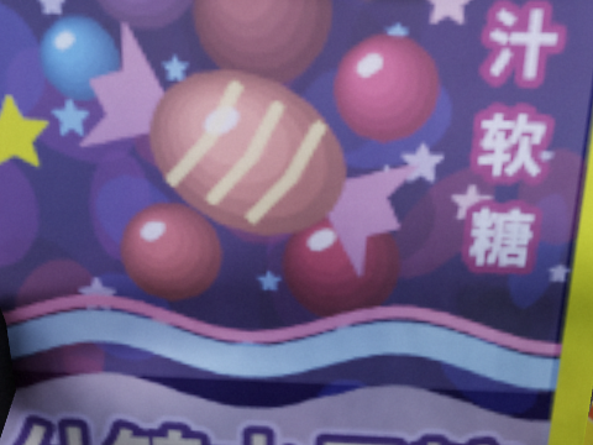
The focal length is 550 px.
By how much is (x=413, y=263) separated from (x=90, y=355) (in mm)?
49

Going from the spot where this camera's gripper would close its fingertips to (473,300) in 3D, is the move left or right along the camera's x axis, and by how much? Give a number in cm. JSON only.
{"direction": "right", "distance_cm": 1.8}

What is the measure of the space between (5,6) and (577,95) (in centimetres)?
7.4

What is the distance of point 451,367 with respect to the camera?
80 millimetres

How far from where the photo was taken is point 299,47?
7.0cm

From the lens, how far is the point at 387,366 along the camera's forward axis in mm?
80

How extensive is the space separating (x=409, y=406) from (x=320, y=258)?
2.6 cm

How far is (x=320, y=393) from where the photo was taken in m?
0.082

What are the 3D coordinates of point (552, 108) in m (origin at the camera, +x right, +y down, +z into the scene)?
(0.033, -0.015, 0.070)

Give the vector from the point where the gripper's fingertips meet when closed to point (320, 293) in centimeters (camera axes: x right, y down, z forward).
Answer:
(-0.3, -0.7, -0.5)

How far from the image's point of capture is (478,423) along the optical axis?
0.081 metres

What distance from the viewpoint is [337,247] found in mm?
76

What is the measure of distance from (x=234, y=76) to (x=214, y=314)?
0.110ft

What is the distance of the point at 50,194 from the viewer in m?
0.078

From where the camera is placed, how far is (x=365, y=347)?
0.080 metres

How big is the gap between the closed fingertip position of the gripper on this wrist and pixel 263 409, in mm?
16

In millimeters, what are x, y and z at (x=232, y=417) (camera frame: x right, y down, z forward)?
(-10, 30, 84)

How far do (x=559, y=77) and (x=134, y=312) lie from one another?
66 millimetres

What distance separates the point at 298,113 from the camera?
72mm

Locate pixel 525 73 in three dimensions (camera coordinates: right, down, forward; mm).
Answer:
(29, -19, 69)
